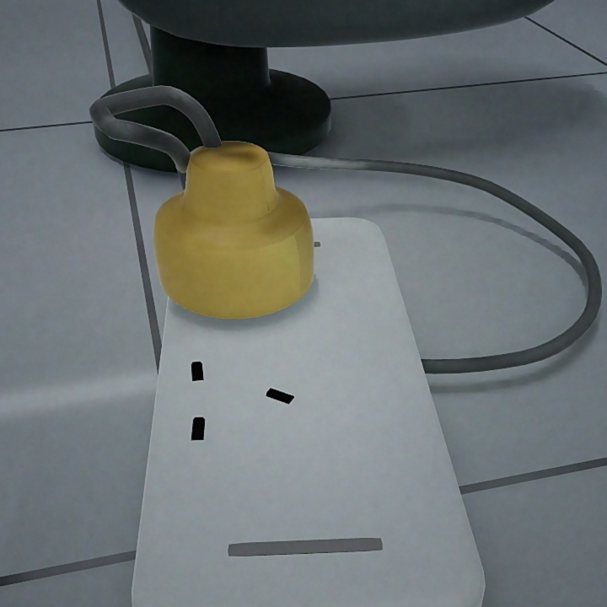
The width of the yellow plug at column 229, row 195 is 43mm.
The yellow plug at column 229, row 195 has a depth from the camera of 211mm.
